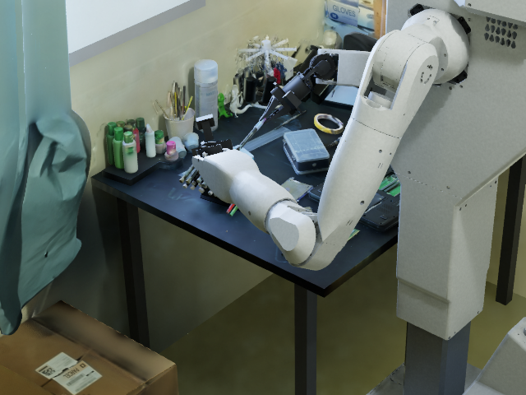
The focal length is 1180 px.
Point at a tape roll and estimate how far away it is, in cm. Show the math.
Pixel: (335, 119)
Endpoints: (313, 118), (343, 129)
Apparent size = √((343 − 313)² + (129 − 118)²) = 32 px
Actual size ≈ 9.8 cm
Distance = focal length × actual size ÷ apparent size = 1180 × 9.8 ÷ 32 = 361.4 cm
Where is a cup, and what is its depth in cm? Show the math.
Pixel: (181, 125)
Endpoints: (165, 122), (192, 123)
Apparent size = √((192 − 165)² + (123 − 122)²) = 27 px
Actual size ≈ 7.8 cm
Distance = focal length × actual size ÷ apparent size = 1180 × 7.8 ÷ 27 = 340.9 cm
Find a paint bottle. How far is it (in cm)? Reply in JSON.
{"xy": [112, 126], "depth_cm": 318.9}
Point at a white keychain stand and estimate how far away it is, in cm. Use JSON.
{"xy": [266, 49], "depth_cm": 352.3}
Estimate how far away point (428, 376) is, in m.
2.982
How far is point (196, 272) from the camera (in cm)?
377.1
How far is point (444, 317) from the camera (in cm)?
282.6
